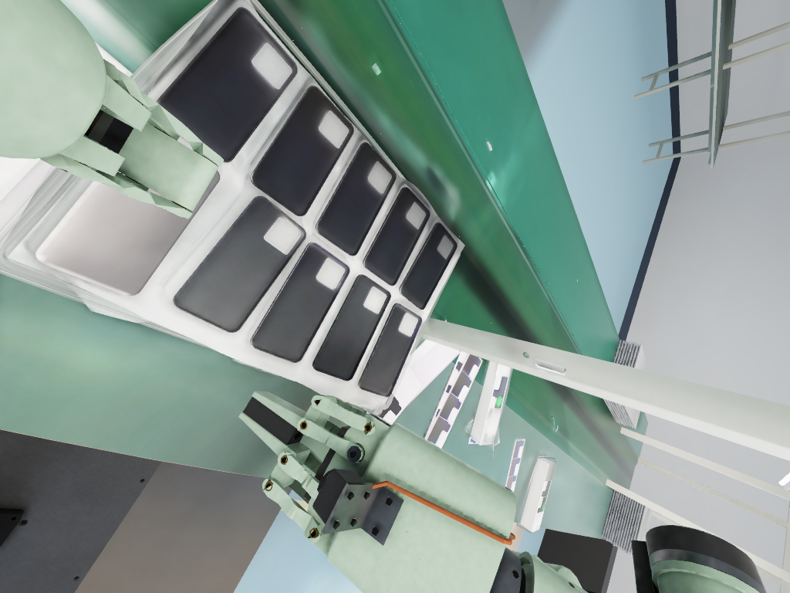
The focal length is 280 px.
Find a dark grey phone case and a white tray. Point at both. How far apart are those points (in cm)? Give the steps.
Dark grey phone case: at (240, 268), depth ≈ 35.8 cm
White tray: at (38, 223), depth ≈ 25.8 cm
Offset in the image plane ≈ 13.6 cm
Depth offset = 35.8 - 25.8 = 10.0 cm
Distance = √(offset in the image plane² + depth offset²) = √(13.6² + 10.0²) = 16.9 cm
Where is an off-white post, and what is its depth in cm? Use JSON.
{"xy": [730, 417], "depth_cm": 28.9}
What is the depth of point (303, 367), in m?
0.43
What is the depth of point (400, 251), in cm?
52.4
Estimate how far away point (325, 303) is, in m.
0.43
